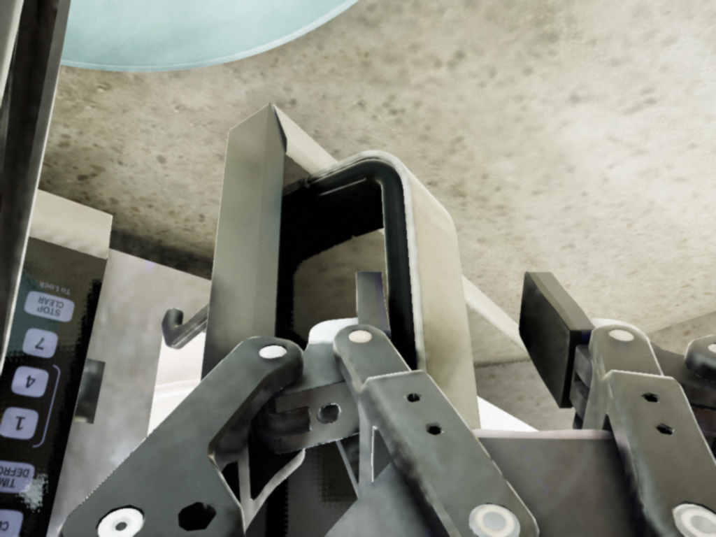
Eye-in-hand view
> distance camera the spot at pixel column 531, row 449
(A) 0.02 m
(B) 0.05 m
(C) 0.10 m
(C)
> The spot at pixel column 661, row 140 — depth?
(A) 0.09 m
(B) 0.19 m
(C) 0.13 m
(D) 0.26 m
(D)
> Tell me the distance from the viewpoint to the spot at pixel column 530, row 264.
(A) 0.36 m
(B) 0.18 m
(C) 0.74 m
(A)
> Is the separation between the spot at pixel column 272, row 36 and the camera under 0.4 m?
(A) No
(B) Yes
(B)
